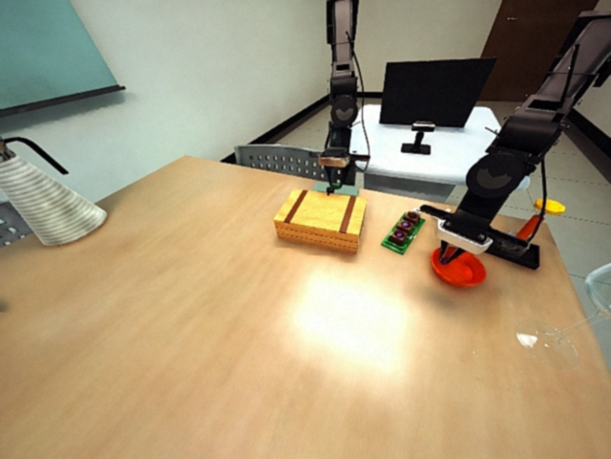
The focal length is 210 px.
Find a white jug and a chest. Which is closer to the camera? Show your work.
White jug: pixel (55, 203), depth: about 55.5 cm
Chest: pixel (301, 220), depth: about 48.4 cm
Depths: 48.4 < 55.5
Answer: chest
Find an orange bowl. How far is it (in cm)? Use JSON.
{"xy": [455, 272], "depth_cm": 42.5}
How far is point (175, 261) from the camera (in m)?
0.512
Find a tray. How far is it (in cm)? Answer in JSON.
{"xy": [394, 248], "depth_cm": 48.1}
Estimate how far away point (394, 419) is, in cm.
27.8
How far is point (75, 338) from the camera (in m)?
0.393
